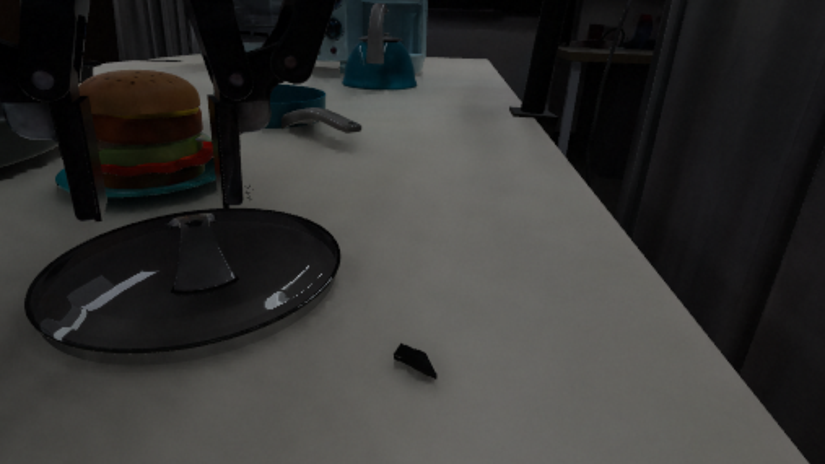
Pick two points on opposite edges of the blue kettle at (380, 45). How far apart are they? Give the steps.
Physical size ≈ 13.1 cm
Opposite edges: (378, 89), (383, 3)
Size in the image = sqrt((383 - 378)^2 + (89 - 3)^2) = 86 px
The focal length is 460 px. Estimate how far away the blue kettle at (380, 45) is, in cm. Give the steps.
Depth = focal length * physical size / size in the image = 460 * 13.1 / 86 = 70.1 cm
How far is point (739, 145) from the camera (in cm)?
101.5
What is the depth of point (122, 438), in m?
0.113
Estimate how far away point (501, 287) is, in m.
0.183
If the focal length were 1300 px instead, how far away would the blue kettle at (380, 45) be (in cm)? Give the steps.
Depth = focal length * physical size / size in the image = 1300 * 13.1 / 86 = 198.0 cm
